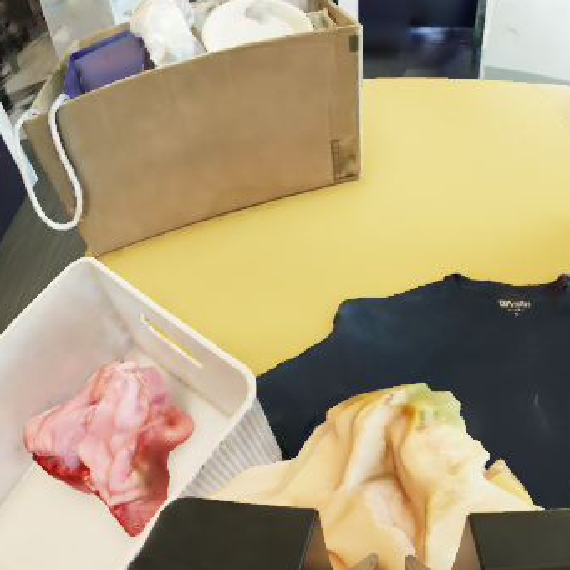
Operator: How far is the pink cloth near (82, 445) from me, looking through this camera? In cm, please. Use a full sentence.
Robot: From the lens, the pink cloth near (82, 445) is about 43.5 cm away.
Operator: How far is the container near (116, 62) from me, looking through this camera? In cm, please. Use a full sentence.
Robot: From the lens, the container near (116, 62) is about 75.6 cm away.
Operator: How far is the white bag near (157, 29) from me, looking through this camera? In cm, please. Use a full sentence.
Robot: From the lens, the white bag near (157, 29) is about 60.0 cm away.
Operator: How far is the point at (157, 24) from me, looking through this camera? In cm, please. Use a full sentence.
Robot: From the lens, the point at (157, 24) is about 60.5 cm away.
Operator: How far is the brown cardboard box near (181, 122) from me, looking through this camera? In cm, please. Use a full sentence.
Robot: From the lens, the brown cardboard box near (181, 122) is about 61.8 cm away.
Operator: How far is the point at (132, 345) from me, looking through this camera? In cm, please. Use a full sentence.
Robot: From the lens, the point at (132, 345) is about 59.4 cm away.
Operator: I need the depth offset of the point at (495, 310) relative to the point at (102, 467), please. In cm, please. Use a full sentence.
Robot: The depth gap between the point at (102, 467) and the farther point at (495, 310) is 12.1 cm.
